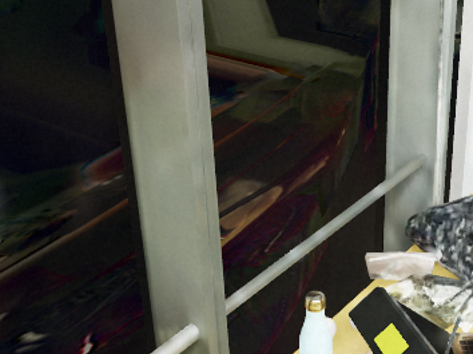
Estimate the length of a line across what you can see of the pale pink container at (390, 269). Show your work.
Real span ~ 17.1 cm
Opposite edges: (367, 266), (433, 266)
Apparent span = 433 - 367 = 66 px
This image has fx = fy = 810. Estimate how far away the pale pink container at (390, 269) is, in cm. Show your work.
Distance = focal length * real span / apparent span = 810 * 17.1 / 66 = 209.9 cm
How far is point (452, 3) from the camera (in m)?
2.215
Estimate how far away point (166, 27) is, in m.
1.403
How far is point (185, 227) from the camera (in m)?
1.589
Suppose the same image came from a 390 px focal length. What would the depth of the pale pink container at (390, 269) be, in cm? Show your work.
Distance = focal length * real span / apparent span = 390 * 17.1 / 66 = 101.0 cm
